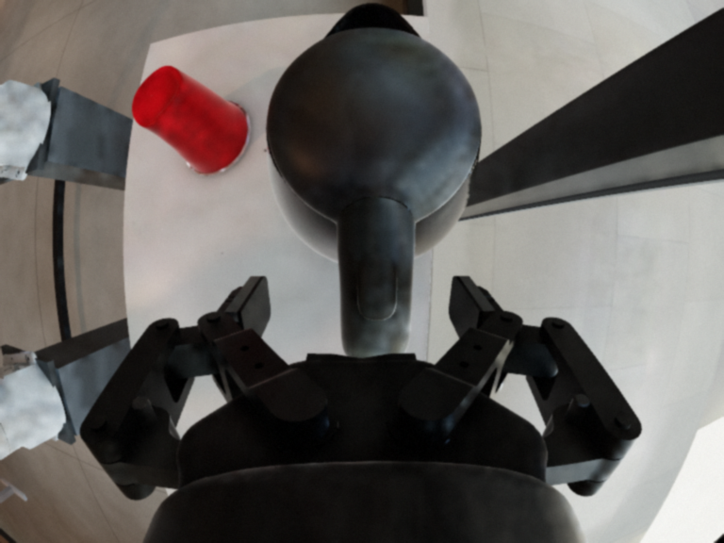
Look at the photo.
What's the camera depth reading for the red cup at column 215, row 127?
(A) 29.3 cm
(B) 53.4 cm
(A)
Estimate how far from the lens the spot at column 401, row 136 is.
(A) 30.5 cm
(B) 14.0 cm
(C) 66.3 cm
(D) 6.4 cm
(B)
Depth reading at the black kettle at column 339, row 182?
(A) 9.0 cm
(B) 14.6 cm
(B)
